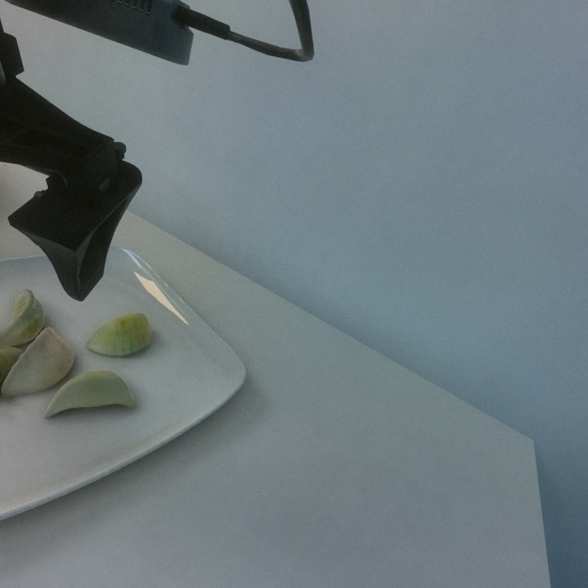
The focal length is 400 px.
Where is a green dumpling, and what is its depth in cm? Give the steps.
Position in the image: (26, 304)
Edges: (15, 344), (33, 295)
Size in pixels = sqrt((33 - 15)^2 + (344 - 295)^2) = 52 px
Real size: about 3.9 cm
Depth = focal length * real size / size in pixels = 400 * 3.9 / 52 = 30.0 cm
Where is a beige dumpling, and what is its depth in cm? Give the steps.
Position in the image: (57, 359)
Edges: (20, 355), (52, 385)
Size in pixels = sqrt((52 - 20)^2 + (385 - 355)^2) = 44 px
Real size: about 3.0 cm
Depth = focal length * real size / size in pixels = 400 * 3.0 / 44 = 27.3 cm
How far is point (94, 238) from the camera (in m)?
0.194
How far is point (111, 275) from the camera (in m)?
0.402
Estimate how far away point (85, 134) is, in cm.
15.4
